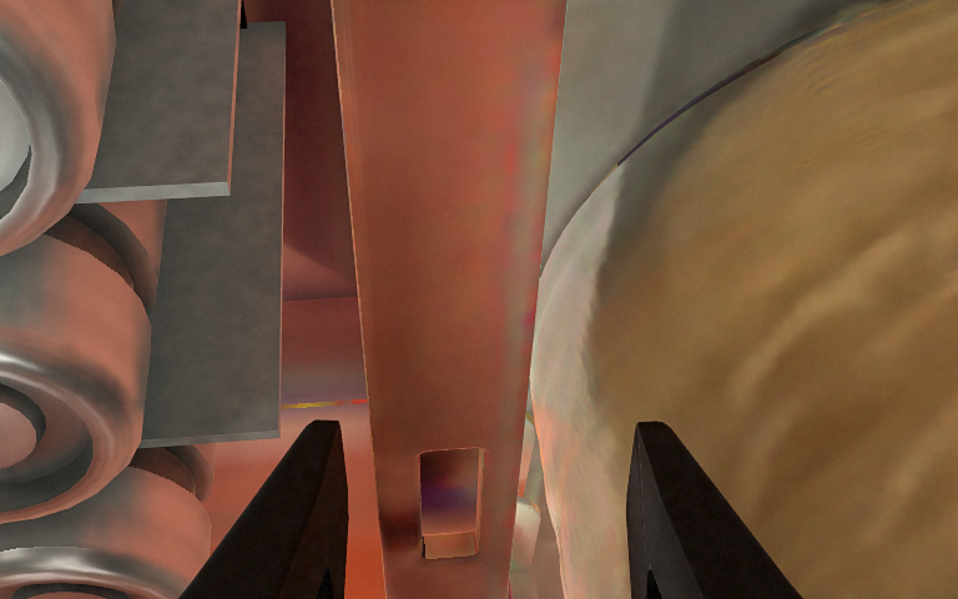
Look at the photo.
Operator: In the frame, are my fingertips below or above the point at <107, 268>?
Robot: Below
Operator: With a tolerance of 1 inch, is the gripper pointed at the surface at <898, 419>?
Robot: Nope
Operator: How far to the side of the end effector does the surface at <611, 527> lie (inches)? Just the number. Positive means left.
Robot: -0.9
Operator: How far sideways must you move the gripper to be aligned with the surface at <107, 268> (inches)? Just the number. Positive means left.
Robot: 1.5
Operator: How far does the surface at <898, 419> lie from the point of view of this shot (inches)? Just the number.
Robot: 6.0
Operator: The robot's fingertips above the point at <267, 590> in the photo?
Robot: Yep
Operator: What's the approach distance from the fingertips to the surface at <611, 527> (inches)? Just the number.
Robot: 1.6
